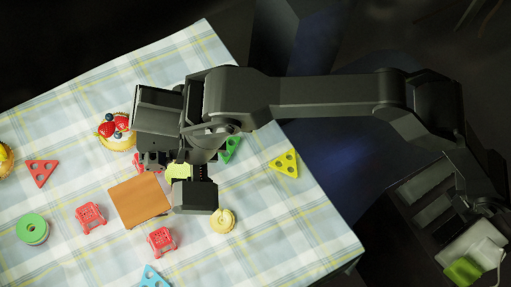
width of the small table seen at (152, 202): 7.4 centimetres
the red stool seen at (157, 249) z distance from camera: 97.9 centimetres
